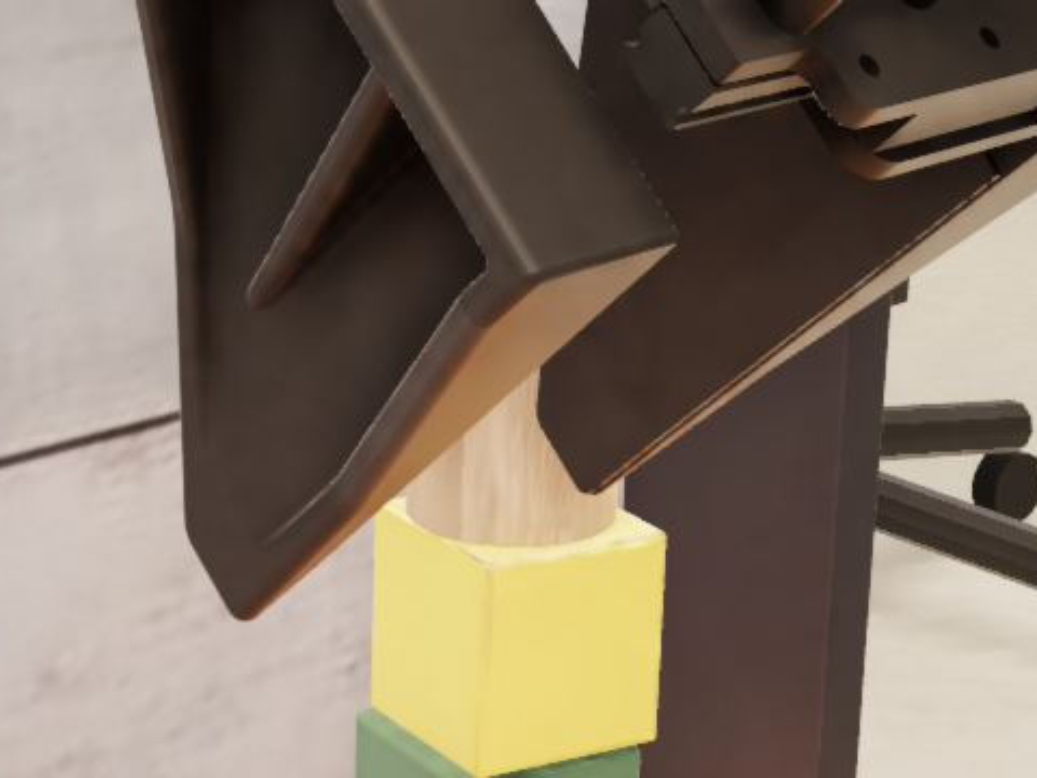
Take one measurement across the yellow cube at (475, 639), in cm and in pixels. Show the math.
True size ≈ 3.9 cm
Edges: (371, 634), (660, 648)
Apparent size = √((660 − 371)² + (648 − 634)²) = 289 px
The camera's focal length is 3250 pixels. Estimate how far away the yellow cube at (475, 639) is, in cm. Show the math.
Depth = focal length × true size / apparent size = 3250 × 3.9 / 289 = 43.9 cm
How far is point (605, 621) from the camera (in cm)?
42.5
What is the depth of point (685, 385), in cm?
37.0
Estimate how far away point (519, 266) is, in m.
0.275
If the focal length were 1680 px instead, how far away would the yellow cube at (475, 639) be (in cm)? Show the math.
Depth = focal length × true size / apparent size = 1680 × 3.9 / 289 = 22.7 cm
